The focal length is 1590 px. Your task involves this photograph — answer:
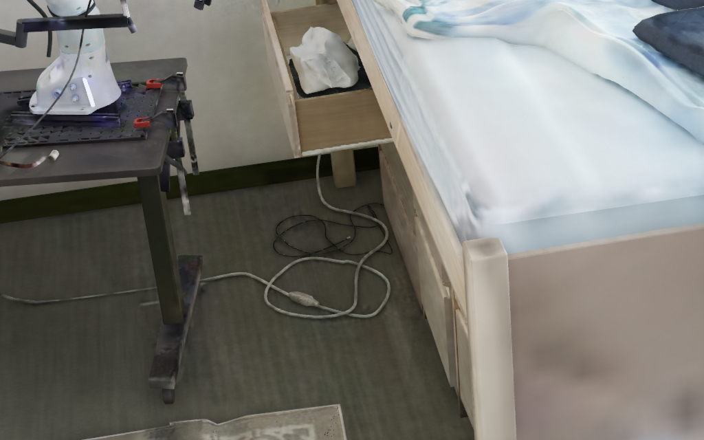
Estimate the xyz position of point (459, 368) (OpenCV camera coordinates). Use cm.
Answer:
(25.7, 35.6, 379.6)

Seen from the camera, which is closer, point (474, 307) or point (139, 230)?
point (474, 307)

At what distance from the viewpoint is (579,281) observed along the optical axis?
273.5 cm

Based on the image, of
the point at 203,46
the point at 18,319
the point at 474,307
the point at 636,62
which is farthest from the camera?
the point at 203,46

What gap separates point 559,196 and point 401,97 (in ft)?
2.083

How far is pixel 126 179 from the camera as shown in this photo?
16.000ft

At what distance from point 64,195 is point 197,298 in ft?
2.270

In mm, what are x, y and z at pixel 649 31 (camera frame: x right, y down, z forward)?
(560, -356, 2991)

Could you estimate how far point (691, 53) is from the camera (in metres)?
2.911

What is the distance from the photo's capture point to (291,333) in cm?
424.7

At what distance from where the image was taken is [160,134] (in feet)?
12.306

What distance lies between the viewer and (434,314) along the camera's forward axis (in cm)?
398.1

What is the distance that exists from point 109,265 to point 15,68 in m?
0.643

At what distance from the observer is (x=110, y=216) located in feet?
15.933

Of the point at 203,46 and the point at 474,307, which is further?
the point at 203,46

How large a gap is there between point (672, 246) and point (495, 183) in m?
0.326

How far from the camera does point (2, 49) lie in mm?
4611
